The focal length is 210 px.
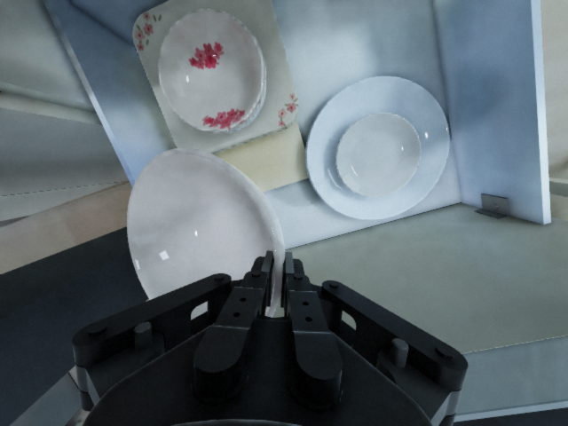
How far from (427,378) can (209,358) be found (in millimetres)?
69

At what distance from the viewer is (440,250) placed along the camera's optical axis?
1.010ft

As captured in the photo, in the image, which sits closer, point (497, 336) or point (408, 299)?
point (497, 336)

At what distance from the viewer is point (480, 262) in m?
0.261

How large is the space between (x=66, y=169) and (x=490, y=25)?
815 mm

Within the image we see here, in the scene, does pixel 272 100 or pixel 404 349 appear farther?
pixel 272 100

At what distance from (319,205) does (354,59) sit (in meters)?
0.282

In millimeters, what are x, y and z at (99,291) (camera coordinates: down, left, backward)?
(145, 339, -389)

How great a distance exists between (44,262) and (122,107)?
33.4 centimetres

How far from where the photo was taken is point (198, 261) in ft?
0.719

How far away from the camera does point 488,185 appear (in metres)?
0.360

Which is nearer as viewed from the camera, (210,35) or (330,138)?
(210,35)

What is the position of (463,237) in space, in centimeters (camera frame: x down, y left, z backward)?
(3.7, -27.3, -32.1)

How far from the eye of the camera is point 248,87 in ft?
1.136

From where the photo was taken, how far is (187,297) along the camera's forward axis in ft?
0.295

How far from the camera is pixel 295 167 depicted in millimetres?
441

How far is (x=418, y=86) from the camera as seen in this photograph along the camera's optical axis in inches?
14.41

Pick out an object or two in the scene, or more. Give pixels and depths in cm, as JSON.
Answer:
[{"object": "small white plate", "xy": [375, 168], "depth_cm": 40.9}]
